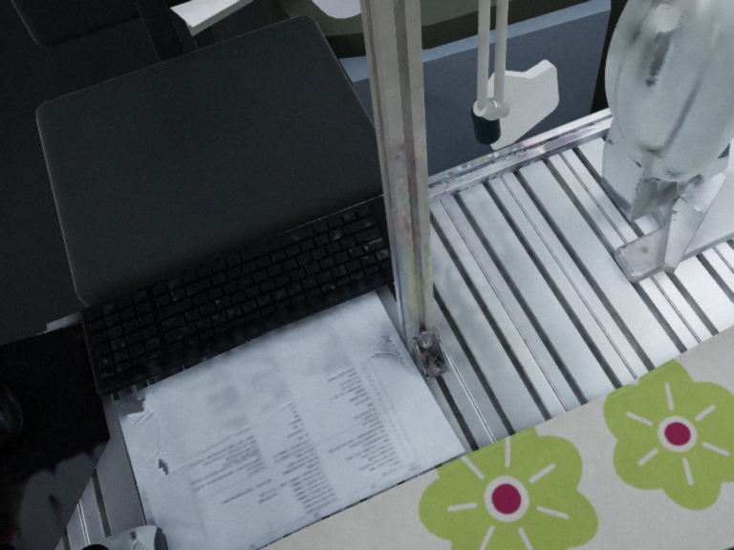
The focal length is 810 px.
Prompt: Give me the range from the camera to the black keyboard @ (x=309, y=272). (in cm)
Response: about 88 cm

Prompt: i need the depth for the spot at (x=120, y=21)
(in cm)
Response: about 144 cm

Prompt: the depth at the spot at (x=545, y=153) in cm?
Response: about 96 cm

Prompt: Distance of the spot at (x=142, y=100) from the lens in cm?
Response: about 146 cm

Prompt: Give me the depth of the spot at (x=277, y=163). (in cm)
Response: about 135 cm

